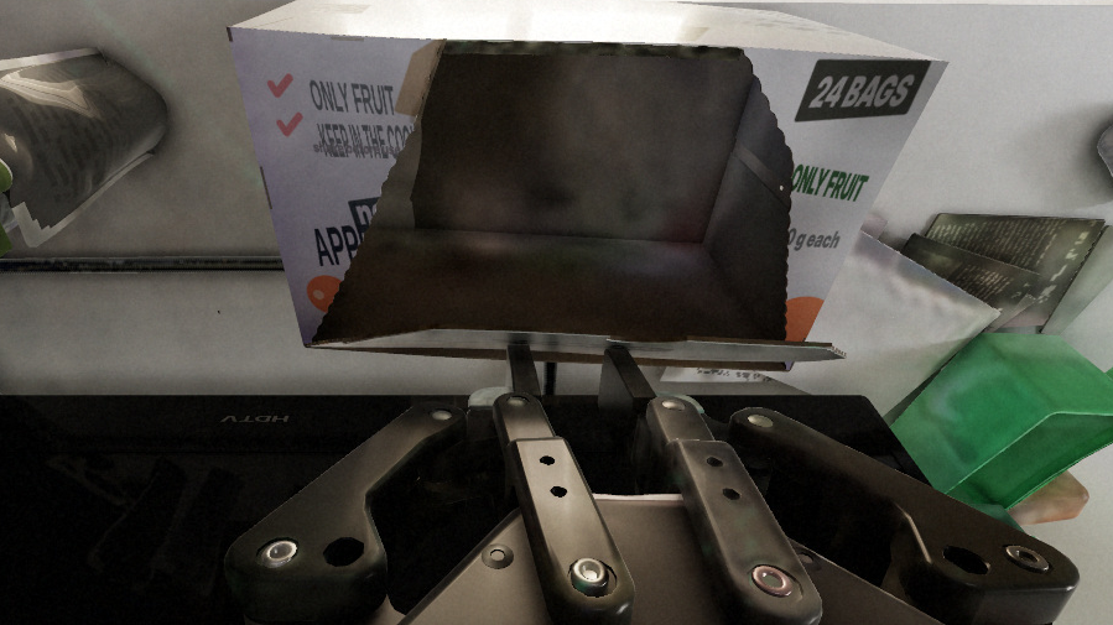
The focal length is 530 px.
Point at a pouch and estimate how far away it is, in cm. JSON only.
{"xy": [40, 162], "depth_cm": 24.4}
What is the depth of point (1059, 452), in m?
0.40
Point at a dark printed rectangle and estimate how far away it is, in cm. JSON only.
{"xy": [972, 267], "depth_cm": 37.0}
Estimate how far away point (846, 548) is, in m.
0.11
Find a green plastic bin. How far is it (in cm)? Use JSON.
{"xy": [1046, 412], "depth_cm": 34.8}
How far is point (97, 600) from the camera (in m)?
0.29
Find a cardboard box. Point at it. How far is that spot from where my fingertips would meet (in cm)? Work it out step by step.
Where the fingertips would meet: pixel (566, 375), depth ≈ 17.2 cm
Cardboard box: pixel (682, 218), depth ≈ 35.5 cm
Forward = object depth − fingertip depth = 35.5 − 17.2 = 18.3 cm
Right of the fingertips ≈ 10.5 cm
Down from the fingertips ≈ -9.6 cm
Total distance = √(forward² + right² + down²) = √(18.3² + 10.5² + (-9.6)²) = 23.2 cm
